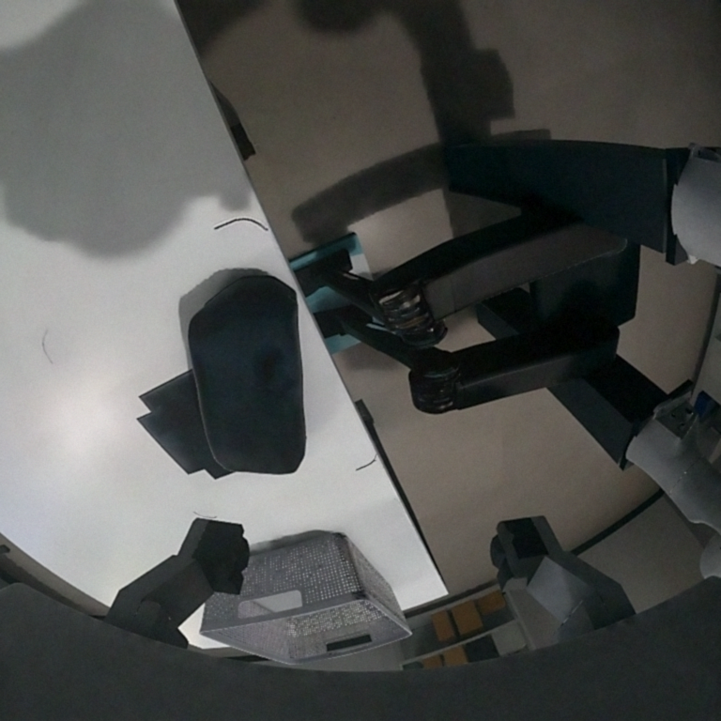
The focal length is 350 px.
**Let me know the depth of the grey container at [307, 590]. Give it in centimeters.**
42.5

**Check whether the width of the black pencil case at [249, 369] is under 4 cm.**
No

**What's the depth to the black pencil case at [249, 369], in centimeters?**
26.4

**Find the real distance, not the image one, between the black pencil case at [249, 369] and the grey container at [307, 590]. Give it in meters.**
0.359

